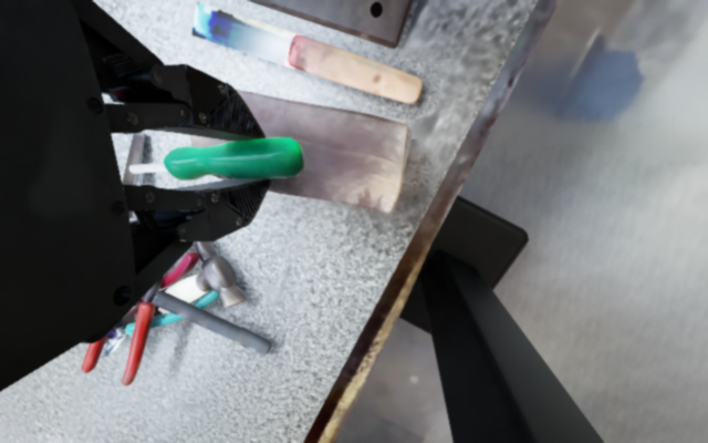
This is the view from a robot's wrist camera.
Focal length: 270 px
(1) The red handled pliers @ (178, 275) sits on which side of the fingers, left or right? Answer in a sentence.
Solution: Aligning the TCP with the red handled pliers @ (178, 275) requires a shift to the left.
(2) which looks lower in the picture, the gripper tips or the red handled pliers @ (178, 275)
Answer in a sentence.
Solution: In the picture, the red handled pliers @ (178, 275) appears lower than the gripper tips.
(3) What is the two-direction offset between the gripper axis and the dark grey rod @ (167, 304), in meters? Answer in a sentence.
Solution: In the gripper's frame, pointing the fingers straight at the dark grey rod @ (167, 304) calls for a shift of 0.139 m to the left and 0.156 m down.
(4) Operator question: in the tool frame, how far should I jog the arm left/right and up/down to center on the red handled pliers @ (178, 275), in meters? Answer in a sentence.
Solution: To center the red handled pliers @ (178, 275) on the tool axis, the gripper moves 0.130 m to the left and 0.125 m down.
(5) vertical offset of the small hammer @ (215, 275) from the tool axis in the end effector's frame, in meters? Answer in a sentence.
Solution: For the arm to point straight at the small hammer @ (215, 275), its up/down shift in the gripper's frame is 0.125 m down.
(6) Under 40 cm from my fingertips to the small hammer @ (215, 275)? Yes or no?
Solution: Yes.
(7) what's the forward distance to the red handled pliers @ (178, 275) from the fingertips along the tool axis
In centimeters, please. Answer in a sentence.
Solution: In the pointing direction, the distance still to close between the jaws and the red handled pliers @ (178, 275) is 7.1 cm.
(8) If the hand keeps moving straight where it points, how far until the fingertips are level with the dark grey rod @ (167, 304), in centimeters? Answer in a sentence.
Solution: Counting only the direction the gripper points, the dark grey rod @ (167, 304) is ahead of the jaw tips by 6.1 cm.
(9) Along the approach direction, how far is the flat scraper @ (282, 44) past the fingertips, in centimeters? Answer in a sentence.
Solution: Along where the gripper points, the separation between its tips and the flat scraper @ (282, 44) is 9.3 cm.
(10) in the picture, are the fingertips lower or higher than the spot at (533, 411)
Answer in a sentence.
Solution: The fingertips are higher in the picture.
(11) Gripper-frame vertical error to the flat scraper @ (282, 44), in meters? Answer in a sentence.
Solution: The up/down offset of the flat scraper @ (282, 44) from the tool axis, in the gripper's frame, is 0.106 m up.
